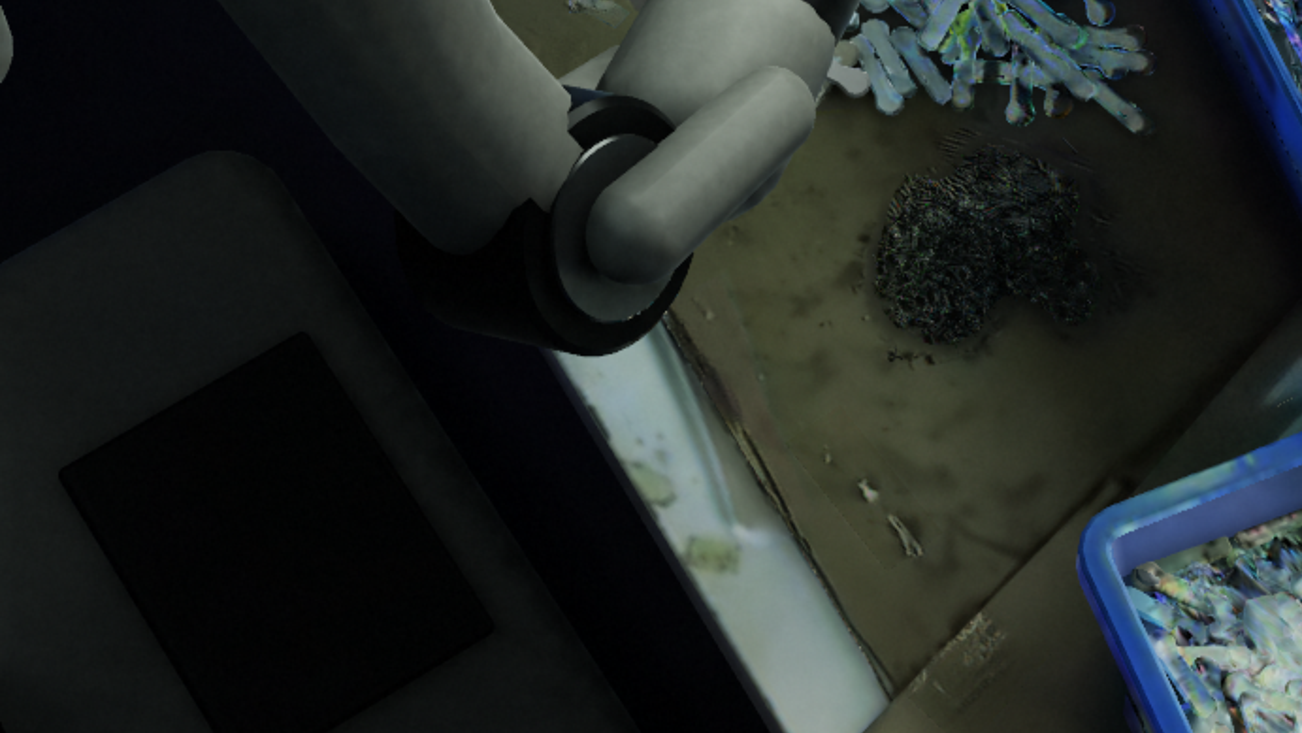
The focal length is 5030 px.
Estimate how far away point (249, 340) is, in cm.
265.9
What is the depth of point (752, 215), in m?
2.113
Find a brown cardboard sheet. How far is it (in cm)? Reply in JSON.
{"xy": [860, 468], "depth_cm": 206.0}
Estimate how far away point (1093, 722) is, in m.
2.009
